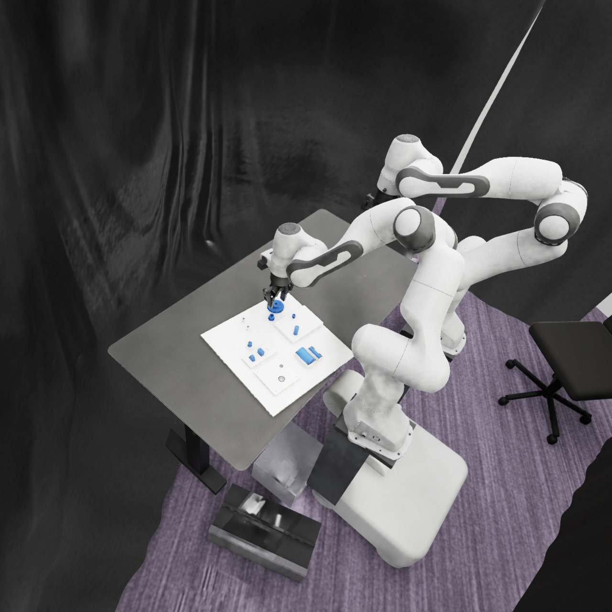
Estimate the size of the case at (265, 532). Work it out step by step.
Physical size ≈ 39.6 cm
Edges: (219, 510), (312, 554)
Size in the image = √((312 - 219)² + (554 - 510)²) = 103 px
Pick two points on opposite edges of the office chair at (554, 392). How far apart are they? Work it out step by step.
Physical size ≈ 63.9 cm
Edges: (554, 321), (554, 443)
Size in the image = 443 - 321 = 122 px
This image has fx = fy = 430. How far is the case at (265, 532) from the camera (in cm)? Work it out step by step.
Distance from the camera = focal length × physical size / size in the image = 430 × 39.6 / 103 = 165.3 cm
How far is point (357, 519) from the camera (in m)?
1.709
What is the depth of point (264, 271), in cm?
173.1
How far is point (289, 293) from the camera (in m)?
1.663
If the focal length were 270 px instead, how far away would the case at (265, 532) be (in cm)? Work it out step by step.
Distance from the camera = focal length × physical size / size in the image = 270 × 39.6 / 103 = 103.8 cm
